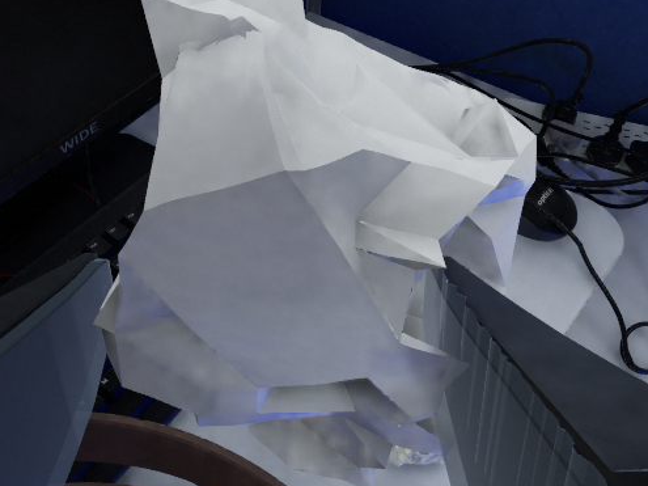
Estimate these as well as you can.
**Which would the camera see as farther away: the white paper ball at [320, 318] or the spot at pixel [64, 77]? Answer in a sentence.**
Out of the white paper ball at [320, 318] and the spot at pixel [64, 77], the one further from the camera is the spot at pixel [64, 77].

**In this picture, how far from the camera is the spot at pixel [643, 287]? Answer in millimetres. Answer in a sentence.**
The spot at pixel [643, 287] has a depth from the camera of 635 millimetres.

**Hey, which is nearer the camera, the spot at pixel [411, 210] or the spot at pixel [604, 235]? Answer in a sentence.**
For the spot at pixel [411, 210] versus the spot at pixel [604, 235], closer to the camera is the spot at pixel [411, 210].

**Order the spot at pixel [512, 206] and the spot at pixel [572, 135] by distance to the camera: which is closest? Answer in a sentence.**
Weighing the spot at pixel [512, 206] against the spot at pixel [572, 135] for camera distance, the nearer is the spot at pixel [512, 206].

**Is it more than 1100 millimetres from the camera to the spot at pixel [642, 113]? (Y/N)**
N

**need distance the spot at pixel [642, 113] to the white paper ball at [320, 318]
Answer in millimetres. Answer in a sentence.**
A straight line from the spot at pixel [642, 113] to the white paper ball at [320, 318] would be 772 millimetres long.

**Say how far the spot at pixel [64, 77] is from the spot at pixel [512, 206]. Answer in millimetres. Answer in a sentence.**
Taking depth into account, the spot at pixel [64, 77] and the spot at pixel [512, 206] are 347 millimetres apart.

**How long would a straight line from the spot at pixel [643, 287] to the spot at pixel [411, 210] be? Answer in millimetres. Answer in a sentence.**
The actual distance between the spot at pixel [643, 287] and the spot at pixel [411, 210] is close to 630 millimetres.

